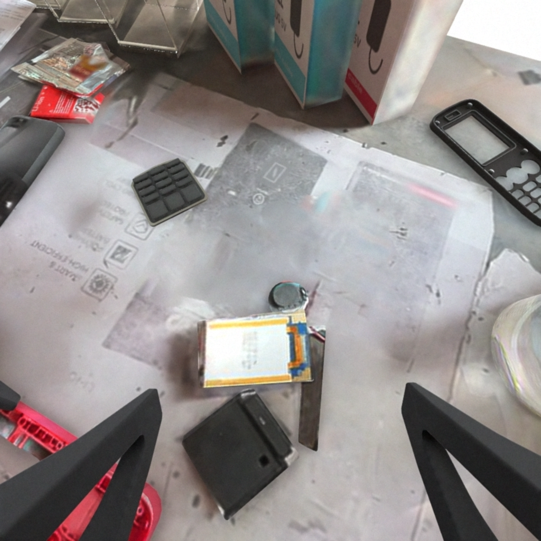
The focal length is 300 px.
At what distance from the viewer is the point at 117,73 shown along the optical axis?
24.7cm

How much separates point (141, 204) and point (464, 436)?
0.21 metres

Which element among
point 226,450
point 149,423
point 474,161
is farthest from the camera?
point 474,161

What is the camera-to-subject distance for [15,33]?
0.911 ft

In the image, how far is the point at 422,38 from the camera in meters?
0.18

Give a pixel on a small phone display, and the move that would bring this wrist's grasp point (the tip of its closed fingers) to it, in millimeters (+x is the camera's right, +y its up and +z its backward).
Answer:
(276, 353), offset (0, 1, -58)

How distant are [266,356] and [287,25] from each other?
225 millimetres

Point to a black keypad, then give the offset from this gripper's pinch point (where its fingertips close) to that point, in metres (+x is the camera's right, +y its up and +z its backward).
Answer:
(170, 177), offset (-0.075, 0.113, -0.105)

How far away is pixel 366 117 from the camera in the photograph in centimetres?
23.3

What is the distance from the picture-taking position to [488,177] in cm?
20.5

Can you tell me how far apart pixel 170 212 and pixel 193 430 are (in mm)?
135

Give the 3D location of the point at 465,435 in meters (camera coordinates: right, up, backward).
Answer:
(0.048, -0.040, -0.073)

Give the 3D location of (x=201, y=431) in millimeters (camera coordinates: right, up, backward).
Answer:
(-35, -82, -153)

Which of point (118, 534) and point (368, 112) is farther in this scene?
point (368, 112)

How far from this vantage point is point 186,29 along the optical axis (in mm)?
269

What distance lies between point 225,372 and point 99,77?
0.828 feet

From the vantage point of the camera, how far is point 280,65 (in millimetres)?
247

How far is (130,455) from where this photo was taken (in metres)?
0.10

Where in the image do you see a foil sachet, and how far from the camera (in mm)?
(69,76), 242 mm
